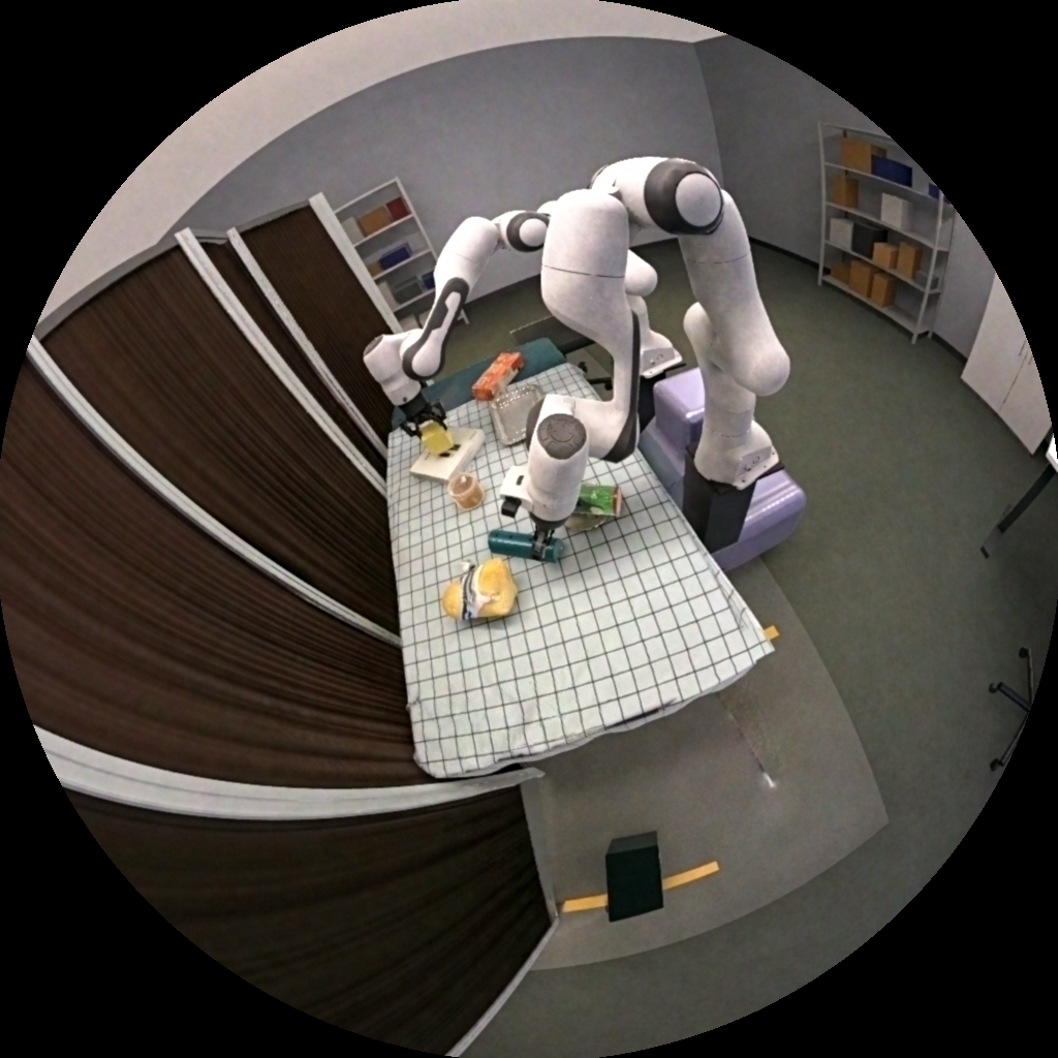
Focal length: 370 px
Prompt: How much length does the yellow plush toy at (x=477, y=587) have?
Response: 0.149 meters.

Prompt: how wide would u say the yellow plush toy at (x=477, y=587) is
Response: 0.100 meters.

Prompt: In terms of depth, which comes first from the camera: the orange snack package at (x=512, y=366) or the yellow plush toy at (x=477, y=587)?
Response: The yellow plush toy.

